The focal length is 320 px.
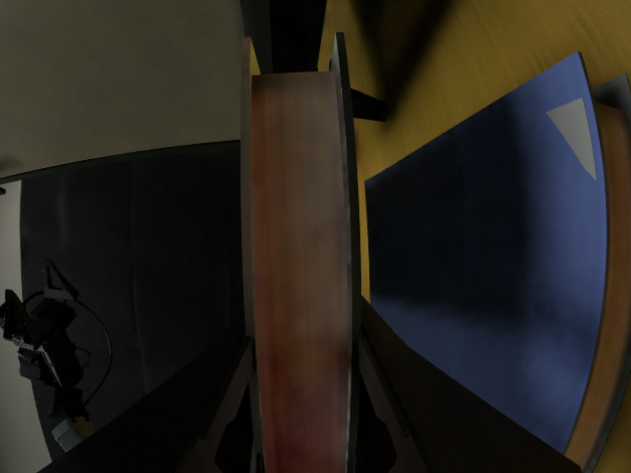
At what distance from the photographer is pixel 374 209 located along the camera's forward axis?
0.901 feet

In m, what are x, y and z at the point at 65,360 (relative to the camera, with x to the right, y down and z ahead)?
(-0.386, 0.202, 0.363)

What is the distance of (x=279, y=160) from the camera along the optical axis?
0.242 ft

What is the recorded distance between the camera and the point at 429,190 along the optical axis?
0.170m

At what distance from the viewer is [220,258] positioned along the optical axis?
1.049m

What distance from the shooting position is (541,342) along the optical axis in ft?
0.279

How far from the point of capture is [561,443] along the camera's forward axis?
0.217 feet

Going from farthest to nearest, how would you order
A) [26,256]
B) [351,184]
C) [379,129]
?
[26,256] → [379,129] → [351,184]

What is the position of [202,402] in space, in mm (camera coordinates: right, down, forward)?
(-18, 28, 46)

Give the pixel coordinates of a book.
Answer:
[323, 285]

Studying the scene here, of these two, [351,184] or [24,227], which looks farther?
[24,227]

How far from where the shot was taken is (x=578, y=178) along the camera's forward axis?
2.73 inches

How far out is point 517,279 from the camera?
10.0 centimetres

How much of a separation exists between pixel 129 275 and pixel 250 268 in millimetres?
1189

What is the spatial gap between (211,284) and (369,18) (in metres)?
0.962

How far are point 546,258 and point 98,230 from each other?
4.302ft

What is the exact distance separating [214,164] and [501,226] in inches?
41.66

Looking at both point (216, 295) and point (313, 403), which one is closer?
point (313, 403)
